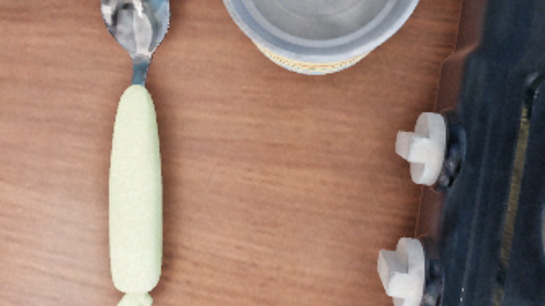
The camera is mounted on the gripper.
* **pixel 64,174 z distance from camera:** 21.9 centimetres.
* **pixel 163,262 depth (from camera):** 21.9 centimetres.
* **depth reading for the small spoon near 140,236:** 20.2 centimetres.
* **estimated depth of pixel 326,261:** 21.5 centimetres.
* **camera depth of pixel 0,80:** 21.6 centimetres.
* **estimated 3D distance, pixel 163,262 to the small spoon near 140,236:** 2.3 centimetres.
